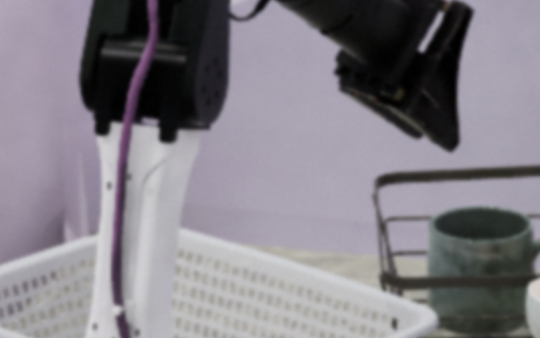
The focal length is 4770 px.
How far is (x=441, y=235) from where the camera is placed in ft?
12.67

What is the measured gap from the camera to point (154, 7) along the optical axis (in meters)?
3.38

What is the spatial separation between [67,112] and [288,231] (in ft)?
0.73

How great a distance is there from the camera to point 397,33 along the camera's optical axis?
12.187 feet

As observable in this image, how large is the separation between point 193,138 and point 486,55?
2.354 ft

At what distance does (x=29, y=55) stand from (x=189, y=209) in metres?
0.23

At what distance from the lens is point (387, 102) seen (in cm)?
372.5

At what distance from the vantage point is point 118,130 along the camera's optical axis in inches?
134.13

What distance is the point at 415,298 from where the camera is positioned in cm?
404.9

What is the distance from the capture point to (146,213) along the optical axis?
11.157 ft

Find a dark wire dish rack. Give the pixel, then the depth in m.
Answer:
(391,280), 3.770 m

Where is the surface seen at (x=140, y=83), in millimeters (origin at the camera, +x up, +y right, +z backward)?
(60, -92, -3384)

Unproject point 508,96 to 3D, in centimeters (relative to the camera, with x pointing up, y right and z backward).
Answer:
(6.3, 20.5, -409.8)

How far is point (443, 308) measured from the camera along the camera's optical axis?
387.8 cm
